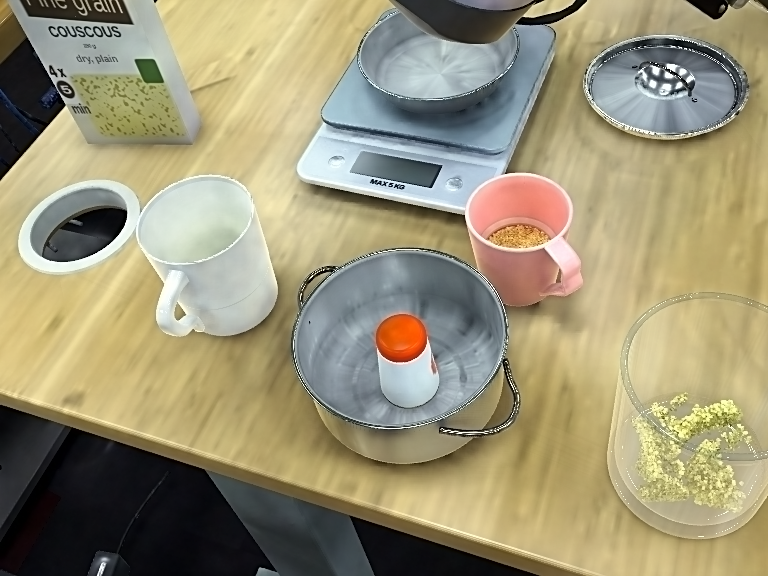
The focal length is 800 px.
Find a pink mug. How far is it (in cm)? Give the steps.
Location: (496, 197)
Edge pixels: (509, 173), (540, 299)
Span in the image = sqrt((540 - 509)**2 + (299 - 173)**2) = 130 px
Actual span ~ 8.2 cm
Distance = focal length * actual span / span in the image = 800 * 8.2 / 130 = 50.5 cm
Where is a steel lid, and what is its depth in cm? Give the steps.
Location: (689, 104)
Edge pixels: (584, 87), (749, 87)
Span in the image = 749 - 584 = 165 px
Actual span ~ 11.9 cm
Distance = focal length * actual span / span in the image = 800 * 11.9 / 165 = 57.7 cm
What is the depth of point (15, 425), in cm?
133.5
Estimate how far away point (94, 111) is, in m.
0.634
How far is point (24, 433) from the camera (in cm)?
132.3
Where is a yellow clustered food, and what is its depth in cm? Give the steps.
Location: (716, 415)
Edge pixels: (700, 419), (738, 411)
Span in the image = sqrt((738 - 700)**2 + (419 - 411)**2) = 39 px
Actual span ~ 2.0 cm
Distance = focal length * actual span / span in the image = 800 * 2.0 / 39 = 41.0 cm
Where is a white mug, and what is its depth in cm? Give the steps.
Location: (212, 217)
Edge pixels: (187, 178), (225, 335)
Span in the image = sqrt((225 - 187)**2 + (335 - 178)**2) = 162 px
Actual span ~ 10.4 cm
Distance = focal length * actual span / span in the image = 800 * 10.4 / 162 = 51.4 cm
